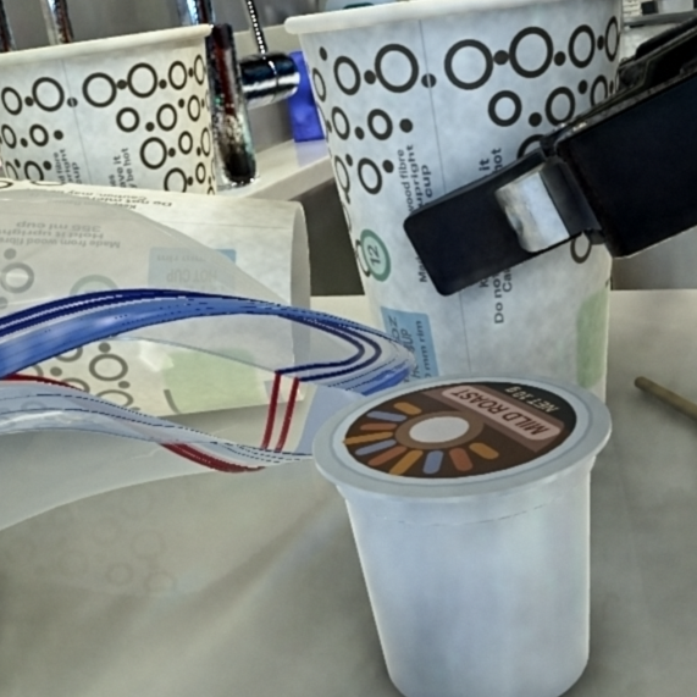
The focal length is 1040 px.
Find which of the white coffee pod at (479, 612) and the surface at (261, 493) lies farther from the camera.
surface at (261, 493)

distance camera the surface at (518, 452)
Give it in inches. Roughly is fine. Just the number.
6

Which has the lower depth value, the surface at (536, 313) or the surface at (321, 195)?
surface at (536, 313)

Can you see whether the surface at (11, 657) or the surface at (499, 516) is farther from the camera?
surface at (11, 657)

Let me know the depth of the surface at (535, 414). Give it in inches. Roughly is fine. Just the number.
7

